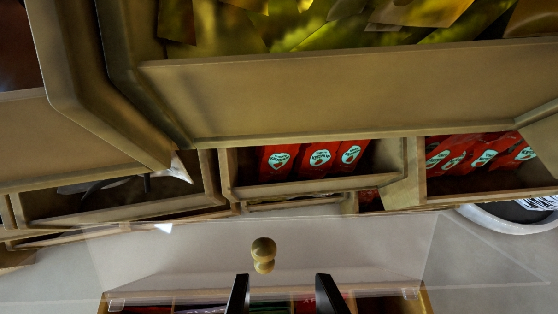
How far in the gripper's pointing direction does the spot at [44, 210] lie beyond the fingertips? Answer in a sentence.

The axial distance from the jaws to the spot at [44, 210] is 7.5cm.

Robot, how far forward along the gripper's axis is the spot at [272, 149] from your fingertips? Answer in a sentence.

The approach-axis offset between the TCP and the spot at [272, 149] is 7.5cm.

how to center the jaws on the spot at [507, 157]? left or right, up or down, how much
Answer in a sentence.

Aiming the tool tip at the spot at [507, 157] without moving forward requires 22.7cm right and 6.8cm up.

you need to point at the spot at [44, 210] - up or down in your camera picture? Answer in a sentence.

For the fingers to point right at the spot at [44, 210], the wrist-cam view says move up.

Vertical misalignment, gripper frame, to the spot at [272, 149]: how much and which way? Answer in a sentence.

Seen from the wrist camera, the spot at [272, 149] sits off the gripper axis vertically, at 7.6cm up.

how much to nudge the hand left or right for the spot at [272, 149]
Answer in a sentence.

Taken left-right from the claw, the spot at [272, 149] is located 0.2cm left.

